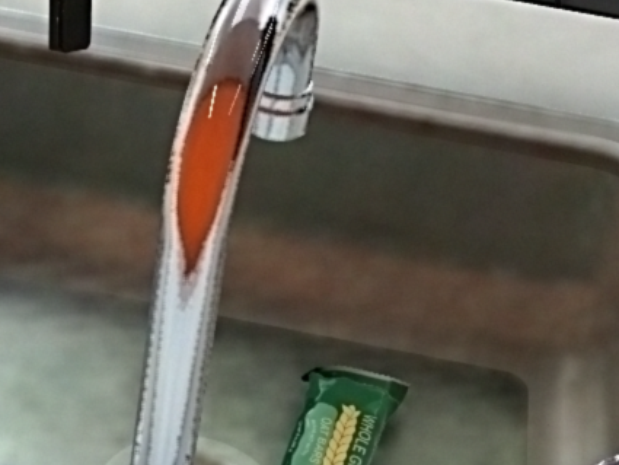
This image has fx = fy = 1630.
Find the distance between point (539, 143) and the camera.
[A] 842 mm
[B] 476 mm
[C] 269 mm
A
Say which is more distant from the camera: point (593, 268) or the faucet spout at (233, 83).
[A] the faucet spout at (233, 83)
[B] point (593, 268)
B
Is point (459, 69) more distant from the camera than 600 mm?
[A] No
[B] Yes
B
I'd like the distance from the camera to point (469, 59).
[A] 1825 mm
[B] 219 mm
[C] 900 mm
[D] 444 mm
C
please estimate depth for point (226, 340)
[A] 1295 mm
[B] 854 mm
B
